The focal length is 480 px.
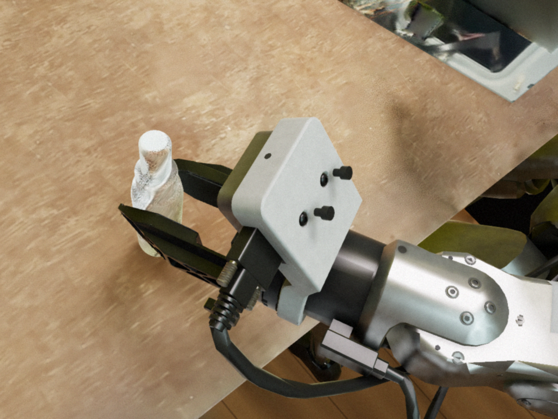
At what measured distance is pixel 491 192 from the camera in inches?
29.02

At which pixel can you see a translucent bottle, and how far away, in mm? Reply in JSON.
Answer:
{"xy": [148, 181], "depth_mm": 235}

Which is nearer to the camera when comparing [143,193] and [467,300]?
[467,300]

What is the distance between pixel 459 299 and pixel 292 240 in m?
0.081

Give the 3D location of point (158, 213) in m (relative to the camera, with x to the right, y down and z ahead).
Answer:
(-0.062, 0.002, 0.247)

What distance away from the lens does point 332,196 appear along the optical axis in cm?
19.7

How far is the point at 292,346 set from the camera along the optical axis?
1.065m

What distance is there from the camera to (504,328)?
20.4 centimetres

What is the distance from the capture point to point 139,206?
0.829ft

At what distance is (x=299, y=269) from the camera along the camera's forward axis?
7.37 inches

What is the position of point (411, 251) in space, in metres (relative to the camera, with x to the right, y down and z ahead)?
(0.060, 0.019, 0.218)

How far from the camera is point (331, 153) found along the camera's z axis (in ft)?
0.637

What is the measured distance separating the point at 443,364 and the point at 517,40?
13.83 inches

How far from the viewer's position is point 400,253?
0.216 metres

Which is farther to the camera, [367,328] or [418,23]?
[418,23]

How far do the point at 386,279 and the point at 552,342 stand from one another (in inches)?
2.84

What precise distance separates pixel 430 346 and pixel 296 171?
98 mm

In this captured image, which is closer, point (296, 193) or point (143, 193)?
point (296, 193)
